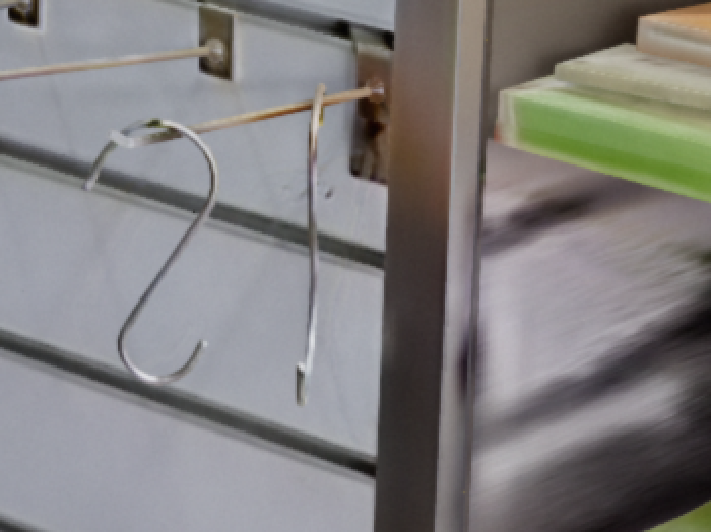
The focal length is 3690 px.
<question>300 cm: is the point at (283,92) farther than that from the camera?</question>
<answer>no</answer>
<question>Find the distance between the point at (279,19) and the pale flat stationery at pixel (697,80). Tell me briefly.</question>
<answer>Straight line: 20 cm.</answer>
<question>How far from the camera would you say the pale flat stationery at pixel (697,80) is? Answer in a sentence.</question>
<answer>It's roughly 163 cm from the lens.</answer>
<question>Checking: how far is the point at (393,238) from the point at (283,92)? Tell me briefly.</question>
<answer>Somewhere around 9 cm.</answer>
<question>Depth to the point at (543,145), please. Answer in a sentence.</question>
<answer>It's about 163 cm away.</answer>
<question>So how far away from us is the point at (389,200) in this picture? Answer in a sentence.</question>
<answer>I'd say 168 cm.</answer>
